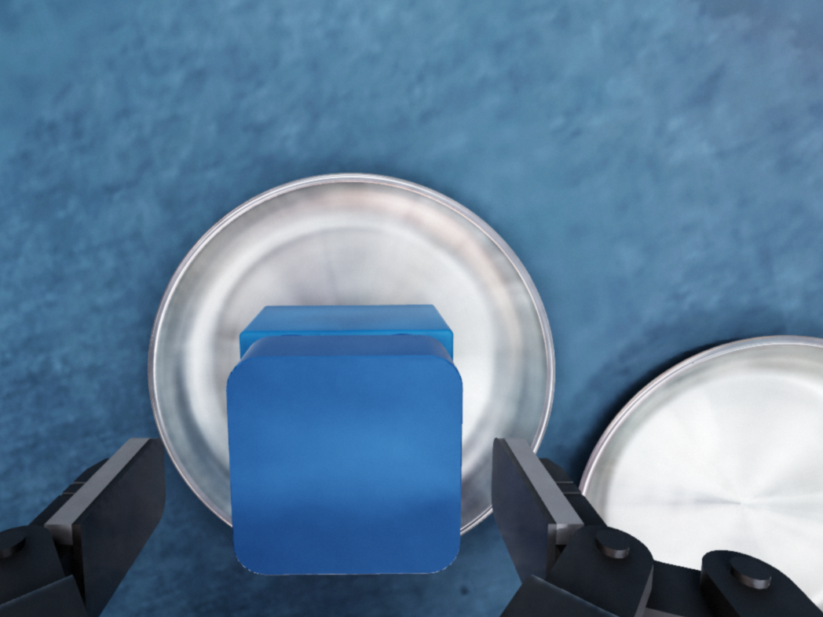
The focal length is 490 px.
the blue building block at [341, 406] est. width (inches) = 2.3
